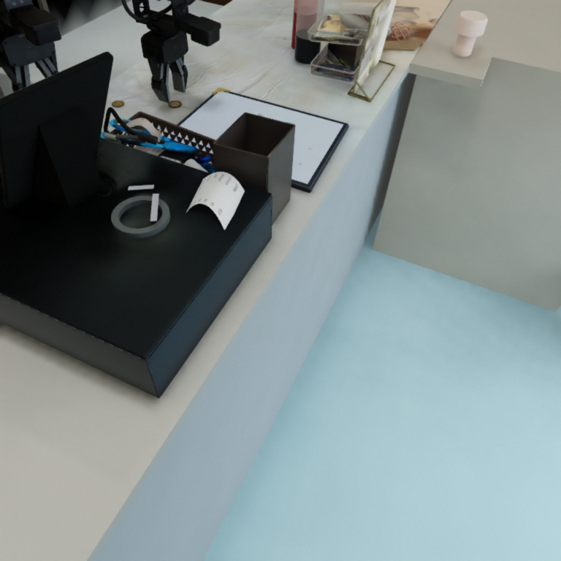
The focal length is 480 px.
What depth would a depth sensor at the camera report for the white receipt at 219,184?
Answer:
Around 70.9 centimetres.
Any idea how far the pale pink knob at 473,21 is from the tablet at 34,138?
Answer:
Around 110.3 centimetres.
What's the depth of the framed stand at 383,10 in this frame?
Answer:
Around 105.9 centimetres.
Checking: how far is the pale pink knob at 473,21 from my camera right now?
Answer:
Around 120.6 centimetres.
